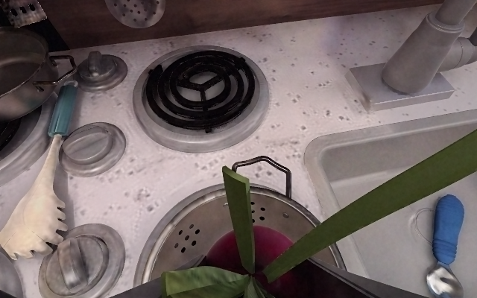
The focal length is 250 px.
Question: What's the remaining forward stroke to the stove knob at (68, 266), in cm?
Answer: 2.4 centimeters

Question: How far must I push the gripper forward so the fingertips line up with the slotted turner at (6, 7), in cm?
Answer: 15.6 centimeters

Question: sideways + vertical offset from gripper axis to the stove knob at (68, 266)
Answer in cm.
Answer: left by 10.8 centimeters and down by 3.5 centimeters

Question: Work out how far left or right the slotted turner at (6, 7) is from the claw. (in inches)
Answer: left by 7.6 inches

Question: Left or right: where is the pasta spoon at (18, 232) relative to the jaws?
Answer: left

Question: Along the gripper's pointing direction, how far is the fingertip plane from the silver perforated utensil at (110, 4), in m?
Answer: 0.159 meters

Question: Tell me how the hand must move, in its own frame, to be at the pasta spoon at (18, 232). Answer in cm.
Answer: left by 14.6 centimeters, down by 2.3 centimeters and forward by 4.0 centimeters

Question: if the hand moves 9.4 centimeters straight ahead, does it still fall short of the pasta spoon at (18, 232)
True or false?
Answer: false

